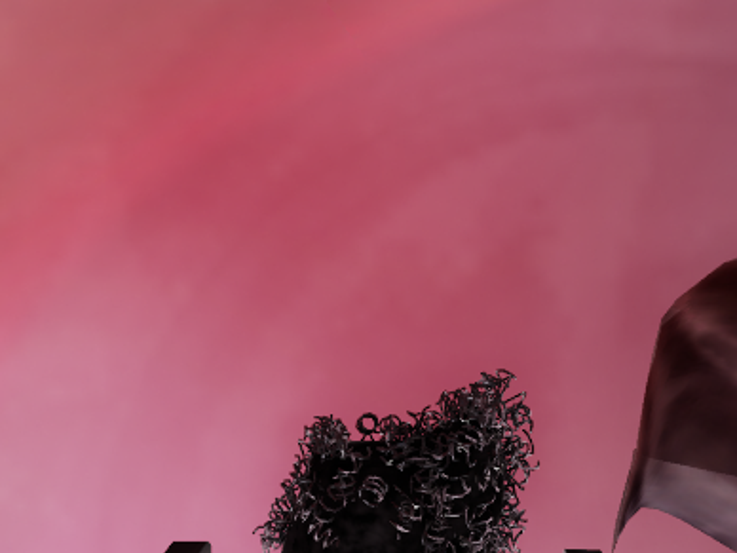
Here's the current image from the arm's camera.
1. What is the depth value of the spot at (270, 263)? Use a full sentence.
Relative to the camera, the spot at (270, 263) sits at a depth of 173 millimetres.
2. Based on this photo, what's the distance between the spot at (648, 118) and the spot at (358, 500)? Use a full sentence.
The direct distance between the spot at (648, 118) and the spot at (358, 500) works out to 97 millimetres.
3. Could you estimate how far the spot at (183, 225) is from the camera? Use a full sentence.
The spot at (183, 225) lies at roughly 154 millimetres from the camera.
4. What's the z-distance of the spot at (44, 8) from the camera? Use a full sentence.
The image puts the spot at (44, 8) at a depth of 91 millimetres.
